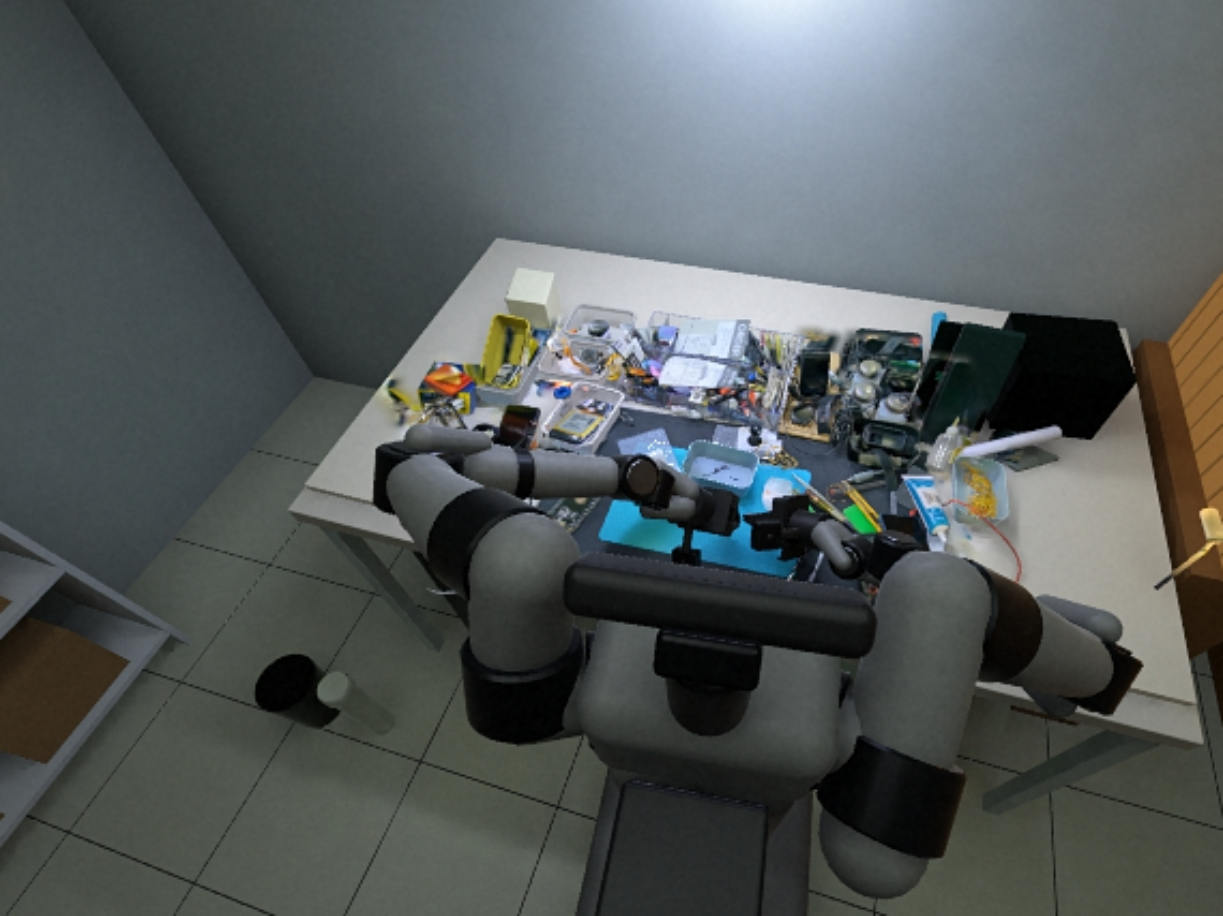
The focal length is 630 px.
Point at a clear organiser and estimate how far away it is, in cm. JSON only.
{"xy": [698, 397], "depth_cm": 122.9}
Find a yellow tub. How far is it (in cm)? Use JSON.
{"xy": [501, 352], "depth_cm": 132.2}
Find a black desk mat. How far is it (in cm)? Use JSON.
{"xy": [822, 473], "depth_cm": 119.4}
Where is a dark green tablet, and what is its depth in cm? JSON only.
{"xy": [970, 378], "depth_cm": 115.5}
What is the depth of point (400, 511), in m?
0.555
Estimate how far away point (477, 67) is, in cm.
136.6
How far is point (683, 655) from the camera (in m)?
0.345
